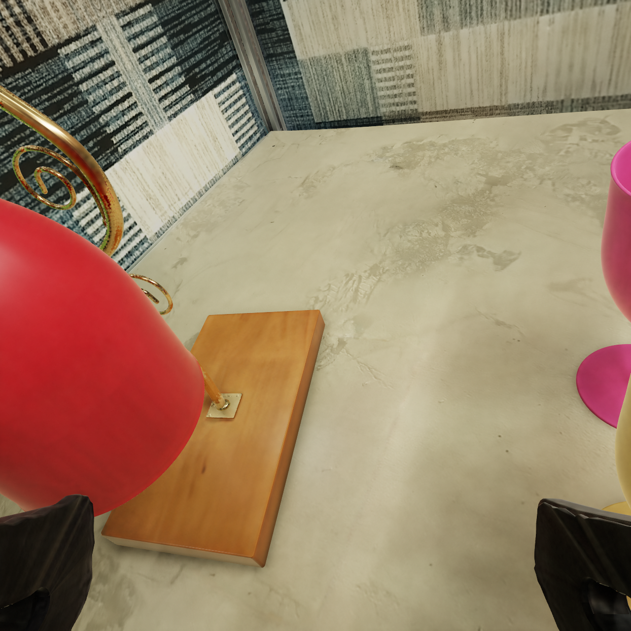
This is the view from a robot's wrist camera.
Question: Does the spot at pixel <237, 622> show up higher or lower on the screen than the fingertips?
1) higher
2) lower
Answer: 2) lower

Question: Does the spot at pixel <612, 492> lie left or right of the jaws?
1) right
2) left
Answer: 1) right

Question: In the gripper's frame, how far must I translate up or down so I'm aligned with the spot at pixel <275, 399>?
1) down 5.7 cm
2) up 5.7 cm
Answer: 1) down 5.7 cm

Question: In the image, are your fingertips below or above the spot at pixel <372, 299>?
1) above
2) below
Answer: 2) below

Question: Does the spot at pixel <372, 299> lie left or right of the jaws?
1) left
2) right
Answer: 2) right

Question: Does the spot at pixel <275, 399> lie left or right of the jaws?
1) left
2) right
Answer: 1) left

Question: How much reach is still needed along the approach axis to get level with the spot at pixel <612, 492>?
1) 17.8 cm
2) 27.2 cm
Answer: 1) 17.8 cm

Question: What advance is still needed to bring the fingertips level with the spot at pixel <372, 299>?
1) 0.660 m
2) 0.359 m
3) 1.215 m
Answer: 2) 0.359 m

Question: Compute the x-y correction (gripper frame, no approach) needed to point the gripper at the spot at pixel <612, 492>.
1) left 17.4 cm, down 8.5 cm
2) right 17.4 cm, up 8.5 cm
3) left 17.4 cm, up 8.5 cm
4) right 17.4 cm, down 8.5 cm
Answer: 4) right 17.4 cm, down 8.5 cm

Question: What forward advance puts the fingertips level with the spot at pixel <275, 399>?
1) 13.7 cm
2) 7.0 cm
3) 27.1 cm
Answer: 3) 27.1 cm

